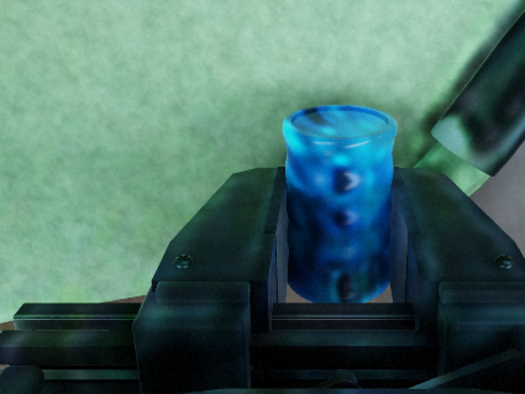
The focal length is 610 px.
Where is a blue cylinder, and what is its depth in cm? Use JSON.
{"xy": [347, 222], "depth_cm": 11.4}
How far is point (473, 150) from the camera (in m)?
0.128
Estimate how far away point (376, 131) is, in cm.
11.5
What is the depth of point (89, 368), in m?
0.089
